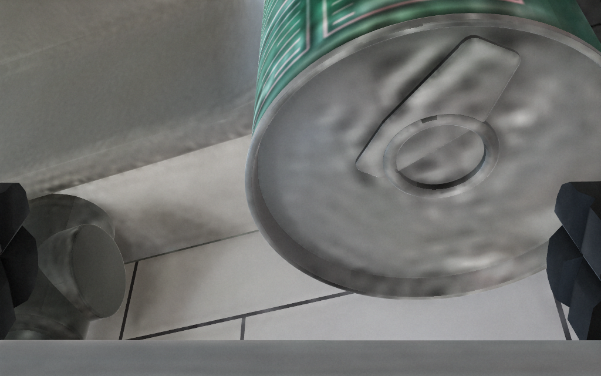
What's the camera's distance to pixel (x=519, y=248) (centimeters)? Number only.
14.0
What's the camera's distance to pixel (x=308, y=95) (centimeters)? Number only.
11.2
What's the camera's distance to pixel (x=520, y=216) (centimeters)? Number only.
13.3
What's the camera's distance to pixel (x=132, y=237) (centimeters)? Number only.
26.6
